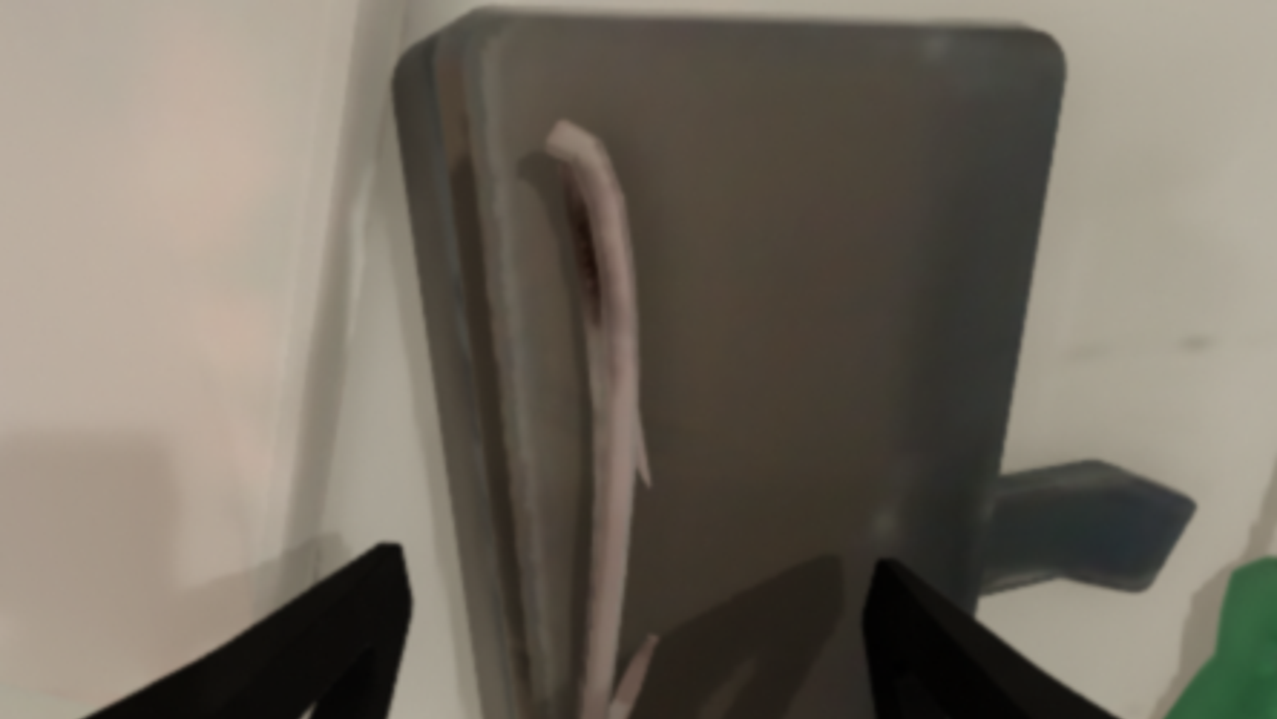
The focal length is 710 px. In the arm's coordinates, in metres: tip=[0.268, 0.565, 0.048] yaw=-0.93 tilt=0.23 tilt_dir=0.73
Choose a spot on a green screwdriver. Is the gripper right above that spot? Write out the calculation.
Green screwdriver: at (1269, 642)
Where the gripper would land: (642, 566)
Gap right in the picture ≈ 0.120 m
Gap up in the picture ≈ -0.020 m
Picture right, in the arm's axes = (cos(yaw), sin(yaw)) = (cos(-0.93), sin(-0.93)) = (0.598, -0.802)
Picture up, in the arm's axes = (-sin(yaw), cos(yaw)) = (0.802, 0.598)
Move = gap right × picture right + gap up × picture up = 0.120 × (0.598, -0.802) + (-0.020) × (0.802, 0.598) = (0.056, -0.108) m
New position = tip + move = (0.268, 0.565) + (0.056, -0.108) = (0.324, 0.457) m
Length of the move = √(0.056² + (-0.108)²) = 0.122 m
Lined up (within 0.02 m)? 0.122 ≥ 0.02, so no
